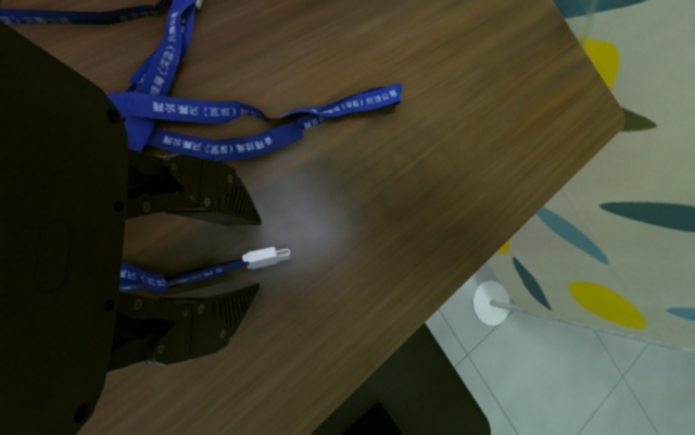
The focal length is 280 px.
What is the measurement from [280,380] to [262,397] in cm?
2.1

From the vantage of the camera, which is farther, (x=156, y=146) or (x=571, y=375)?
(x=571, y=375)

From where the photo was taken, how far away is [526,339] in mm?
1192

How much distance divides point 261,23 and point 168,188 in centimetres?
26.3

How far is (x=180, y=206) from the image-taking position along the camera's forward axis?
0.115 m

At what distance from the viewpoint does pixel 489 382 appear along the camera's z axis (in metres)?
1.124

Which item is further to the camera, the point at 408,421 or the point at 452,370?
the point at 452,370

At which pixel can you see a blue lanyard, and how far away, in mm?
(173, 41), 258 mm

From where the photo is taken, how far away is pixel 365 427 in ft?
2.069

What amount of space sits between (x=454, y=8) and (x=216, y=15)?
11.61 inches

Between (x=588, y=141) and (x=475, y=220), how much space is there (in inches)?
9.02

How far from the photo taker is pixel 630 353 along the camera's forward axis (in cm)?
132.7

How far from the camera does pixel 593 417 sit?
1228 millimetres

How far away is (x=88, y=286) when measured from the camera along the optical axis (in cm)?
6.2

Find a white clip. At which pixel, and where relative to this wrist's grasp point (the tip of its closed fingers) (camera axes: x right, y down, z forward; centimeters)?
[266,260], offset (0.5, 1.2, 4.4)

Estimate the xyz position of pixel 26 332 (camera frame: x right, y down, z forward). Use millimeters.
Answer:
(-59, 21, 51)

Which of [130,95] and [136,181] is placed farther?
[130,95]

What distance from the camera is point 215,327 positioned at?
0.142 metres

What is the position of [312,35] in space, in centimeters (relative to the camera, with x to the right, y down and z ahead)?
(-3.9, -20.3, 30.9)
